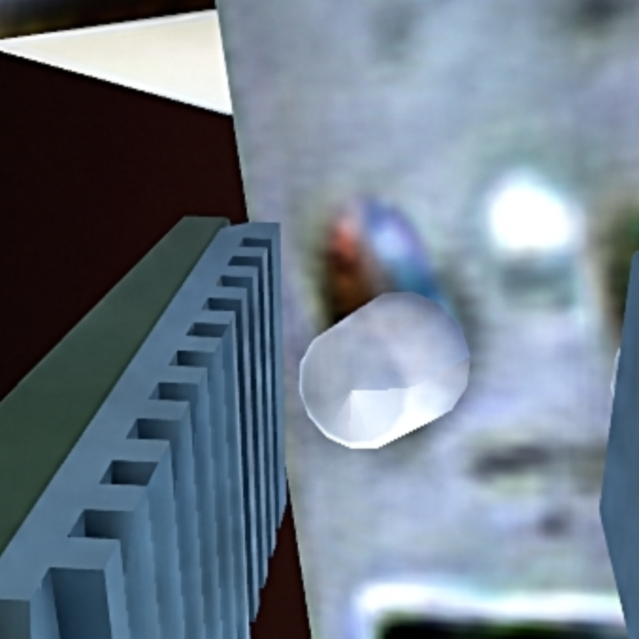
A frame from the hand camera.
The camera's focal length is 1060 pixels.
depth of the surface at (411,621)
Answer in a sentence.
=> The distance from the camera to the surface at (411,621) is 12.1 cm.
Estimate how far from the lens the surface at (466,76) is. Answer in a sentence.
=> The z-distance from the camera to the surface at (466,76) is 10.7 cm.
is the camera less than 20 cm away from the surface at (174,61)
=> no
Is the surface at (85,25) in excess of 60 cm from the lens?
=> no
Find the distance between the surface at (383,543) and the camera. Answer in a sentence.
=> Seen from the camera, the surface at (383,543) lies at a depth of 12.1 cm.
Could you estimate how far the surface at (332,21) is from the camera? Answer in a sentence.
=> Relative to the camera, the surface at (332,21) sits at a depth of 11.2 cm.
